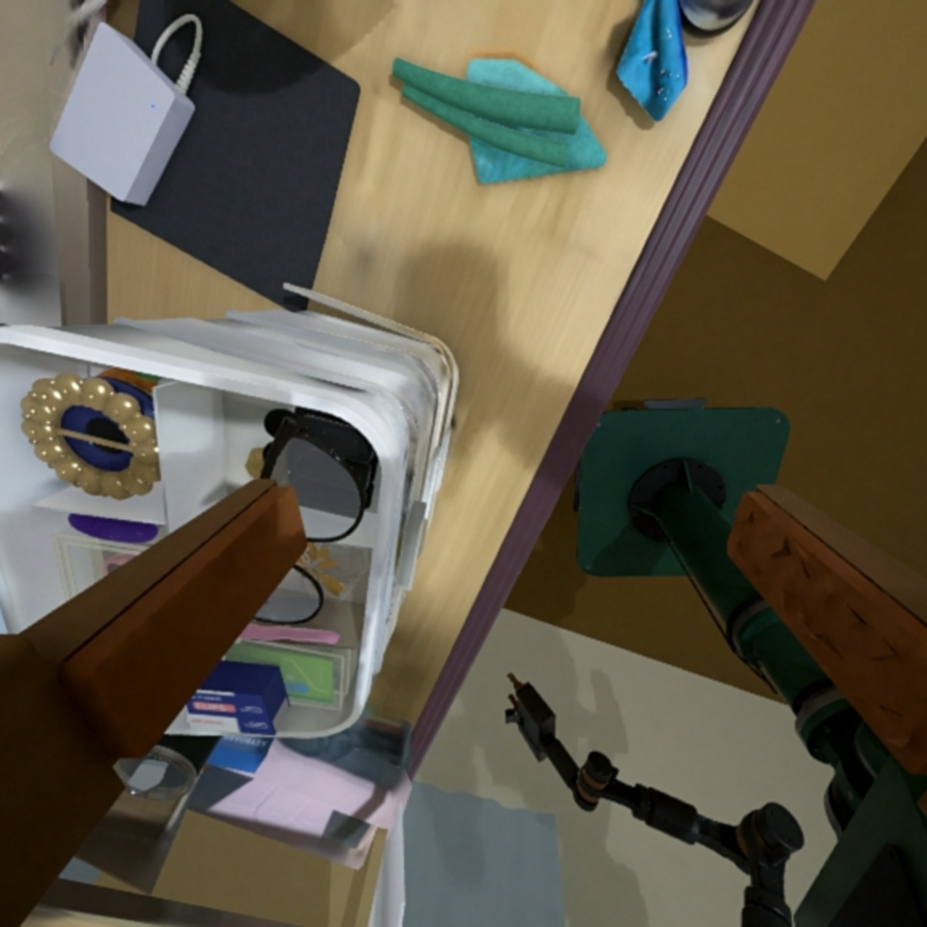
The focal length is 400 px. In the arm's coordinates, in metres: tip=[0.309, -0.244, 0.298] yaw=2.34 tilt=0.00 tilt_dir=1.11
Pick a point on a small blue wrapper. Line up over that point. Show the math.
Small blue wrapper: pixel (650, 74)
Spot straight below the gripper: (508, 325)
Error right in the picture ≈ 0.107 m
Error up in the picture ≈ 0.183 m
Picture right, in the arm's axes = (cos(yaw), sin(yaw)) = (cos(2.34), sin(2.34)) = (-0.696, 0.718)
Picture up, in the arm's axes = (-sin(yaw), cos(yaw)) = (-0.718, -0.696)
Move = error right · picture right + error up · picture up = 0.107 · (-0.696, 0.718) + 0.183 · (-0.718, -0.696) = (-0.206, -0.051) m
New position = tip + move = (0.309, -0.244) + (-0.206, -0.051) = (0.103, -0.295) m
Distance to move = √((-0.206)² + (-0.051)²) = 0.212 m
Already lined up (within 0.02 m)? 0.212 ≥ 0.02, so no
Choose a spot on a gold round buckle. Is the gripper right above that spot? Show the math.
Gold round buckle: pixel (140, 432)
Spot straight below the gripper: (508, 325)
Error right in the picture ≈ -0.177 m
Error up in the picture ≈ -0.029 m
Picture right, in the arm's axes = (cos(yaw), sin(yaw)) = (cos(2.34), sin(2.34)) = (-0.696, 0.718)
Picture up, in the arm's axes = (-sin(yaw), cos(yaw)) = (-0.718, -0.696)
Move = error right · picture right + error up · picture up = -0.177 · (-0.696, 0.718) + (-0.029) · (-0.718, -0.696) = (0.144, -0.107) m
New position = tip + move = (0.309, -0.244) + (0.144, -0.107) = (0.453, -0.351) m
Distance to move = √(0.144² + (-0.107)²) = 0.179 m
Lined up (within 0.02 m)? 0.179 ≥ 0.02, so no
